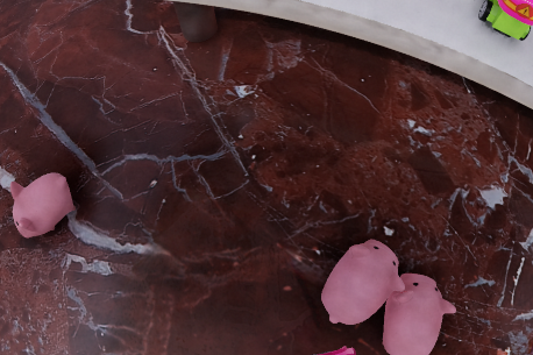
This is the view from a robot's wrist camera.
Q1. Any idea how wide the pink toy at (359, 279) is? Use a full sentence.
A1. The real width of the pink toy at (359, 279) is roughly 0.03m.

Q2. Find the distance between the pink toy at (359, 279) and the camera. Use a full sentence.
A2. From the viewpoint of this photo, the pink toy at (359, 279) is 0.17m away.

Q3. What's the physical length of the pink toy at (359, 279)? Use a full sentence.
A3. Based on the photo, the length of the pink toy at (359, 279) is estimated at 0.04m.

